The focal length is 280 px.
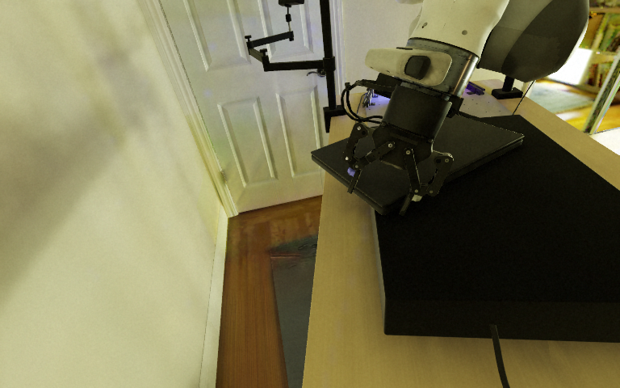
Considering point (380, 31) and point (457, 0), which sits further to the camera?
point (380, 31)

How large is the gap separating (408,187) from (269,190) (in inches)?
64.55

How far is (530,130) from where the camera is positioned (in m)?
0.58

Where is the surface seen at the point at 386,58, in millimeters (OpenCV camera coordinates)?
(84, -148, 306)

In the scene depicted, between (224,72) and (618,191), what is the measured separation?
159.2 centimetres

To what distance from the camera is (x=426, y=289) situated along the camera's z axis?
323mm

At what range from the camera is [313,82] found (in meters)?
1.65

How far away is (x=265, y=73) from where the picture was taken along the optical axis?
1.57 metres

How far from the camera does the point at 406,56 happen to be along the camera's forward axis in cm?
29.4

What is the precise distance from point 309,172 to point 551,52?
5.585ft

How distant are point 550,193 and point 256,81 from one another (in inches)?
58.44

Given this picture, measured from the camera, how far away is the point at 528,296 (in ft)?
0.99

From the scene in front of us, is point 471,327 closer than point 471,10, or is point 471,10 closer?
point 471,10

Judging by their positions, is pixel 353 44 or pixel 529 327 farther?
pixel 353 44

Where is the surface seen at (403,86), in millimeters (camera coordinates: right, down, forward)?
(120, -138, 358)

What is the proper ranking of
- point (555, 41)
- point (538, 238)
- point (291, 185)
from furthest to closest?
1. point (291, 185)
2. point (538, 238)
3. point (555, 41)

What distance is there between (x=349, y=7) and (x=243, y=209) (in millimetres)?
1436

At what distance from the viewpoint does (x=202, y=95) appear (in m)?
1.57

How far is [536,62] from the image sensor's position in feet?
1.10

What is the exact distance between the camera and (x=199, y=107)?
5.258 ft

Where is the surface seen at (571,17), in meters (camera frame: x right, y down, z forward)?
(0.290, -0.195, 0.309)

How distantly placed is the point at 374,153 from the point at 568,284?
26.2cm

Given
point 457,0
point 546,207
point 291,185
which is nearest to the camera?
point 457,0
